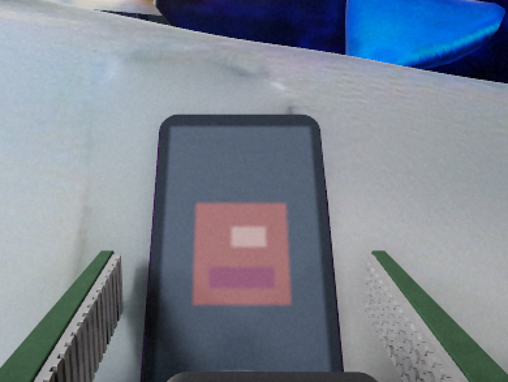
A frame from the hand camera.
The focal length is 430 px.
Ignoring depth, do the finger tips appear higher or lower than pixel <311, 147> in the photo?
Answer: lower
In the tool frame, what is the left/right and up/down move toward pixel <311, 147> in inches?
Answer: right 1.3 inches, up 1.6 inches
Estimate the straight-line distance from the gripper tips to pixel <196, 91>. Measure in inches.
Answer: 3.4 inches
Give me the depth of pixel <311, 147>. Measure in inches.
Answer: 7.6 inches
